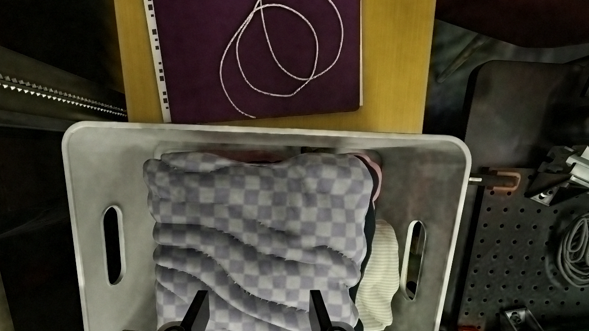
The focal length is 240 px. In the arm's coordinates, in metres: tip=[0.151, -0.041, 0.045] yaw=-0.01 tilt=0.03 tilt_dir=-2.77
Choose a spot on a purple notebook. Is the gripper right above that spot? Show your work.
Purple notebook: pixel (190, 30)
Going straight down, the gripper lands at: (262, 269)
Error right in the image ≈ -0.112 m
Error up in the image ≈ 0.274 m
Image right, in the arm's axes = (cos(yaw), sin(yaw)) = (cos(-0.01), sin(-0.01)) = (1.000, -0.010)
Image up, in the arm's axes = (-sin(yaw), cos(yaw)) = (0.010, 1.000)
Move = error right × image right + error up × image up = -0.112 × (1.000, -0.010) + 0.274 × (0.010, 1.000) = (-0.109, 0.275) m
Goal = tip + move = (0.151, -0.041) + (-0.109, 0.275) = (0.042, 0.234) m
Length of the move = √((-0.109)² + 0.275²) = 0.296 m
Lined up (within 0.02 m)? 0.296 ≥ 0.02, so no
